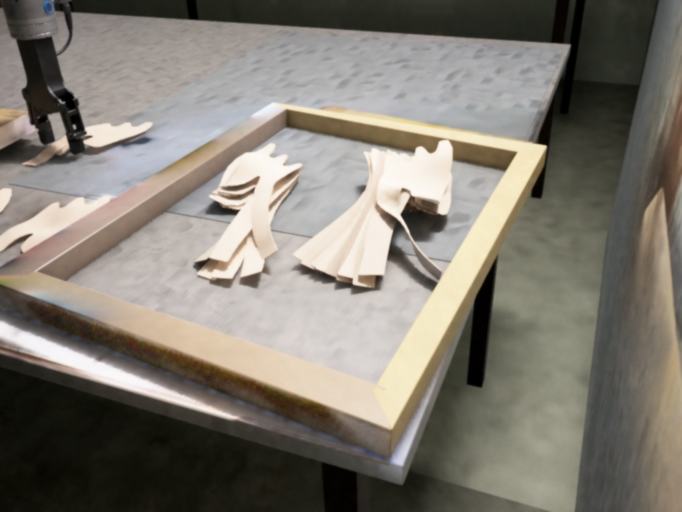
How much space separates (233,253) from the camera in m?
0.651

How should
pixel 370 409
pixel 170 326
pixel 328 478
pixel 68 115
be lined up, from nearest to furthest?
pixel 370 409 → pixel 170 326 → pixel 328 478 → pixel 68 115

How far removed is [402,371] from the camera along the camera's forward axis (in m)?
0.479

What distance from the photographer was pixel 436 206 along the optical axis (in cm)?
70.0

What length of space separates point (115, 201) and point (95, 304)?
7.60 inches

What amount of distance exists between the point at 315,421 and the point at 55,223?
0.427 m

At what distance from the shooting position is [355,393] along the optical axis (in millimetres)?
462

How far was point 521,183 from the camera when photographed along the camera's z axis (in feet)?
2.394

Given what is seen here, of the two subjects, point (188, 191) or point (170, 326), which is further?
point (188, 191)

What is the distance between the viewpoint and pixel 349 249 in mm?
642

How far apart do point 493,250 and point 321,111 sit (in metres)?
0.410

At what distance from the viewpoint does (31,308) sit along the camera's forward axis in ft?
1.917

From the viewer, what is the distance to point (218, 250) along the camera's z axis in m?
0.656

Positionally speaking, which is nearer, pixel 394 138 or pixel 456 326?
pixel 456 326

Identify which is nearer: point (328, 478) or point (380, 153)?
point (328, 478)

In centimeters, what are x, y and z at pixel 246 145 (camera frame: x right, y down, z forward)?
(-12.4, -14.5, 88.4)

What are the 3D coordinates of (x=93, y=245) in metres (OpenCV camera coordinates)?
(-0.246, -0.010, 0.668)

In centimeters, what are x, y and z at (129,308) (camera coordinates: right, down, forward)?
(-17.4, 4.3, 55.5)

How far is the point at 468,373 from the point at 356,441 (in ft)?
4.295

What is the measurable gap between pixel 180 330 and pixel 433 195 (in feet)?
1.024

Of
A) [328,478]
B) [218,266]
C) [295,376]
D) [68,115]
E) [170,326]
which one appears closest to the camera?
[295,376]

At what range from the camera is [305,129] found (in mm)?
957

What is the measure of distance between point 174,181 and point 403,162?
0.852 ft
